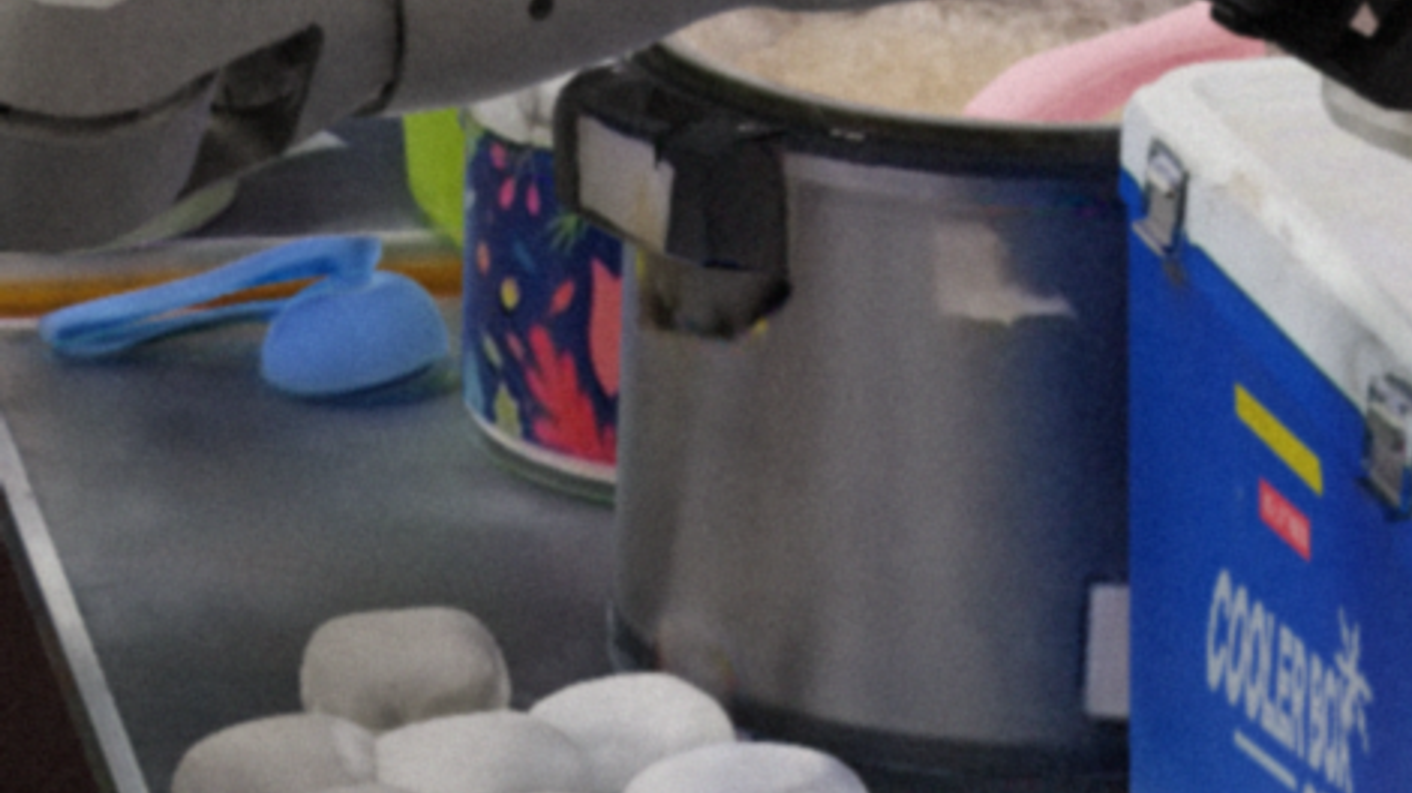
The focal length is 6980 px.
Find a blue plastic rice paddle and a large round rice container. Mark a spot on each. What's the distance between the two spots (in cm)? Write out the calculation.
Blue plastic rice paddle: pixel (395, 328), depth ≈ 350.5 cm
Large round rice container: pixel (761, 28), depth ≈ 321.2 cm
Difference across the image ≈ 24.6 cm
Depth difference = 350.5 − 321.2 = 29.3 cm
Straight-line distance = √(difference across the image² + depth difference²) = √(24.6² + 29.3²) = 38.3 cm
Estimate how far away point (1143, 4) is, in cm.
327.2
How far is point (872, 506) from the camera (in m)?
3.001
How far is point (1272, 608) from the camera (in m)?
2.742
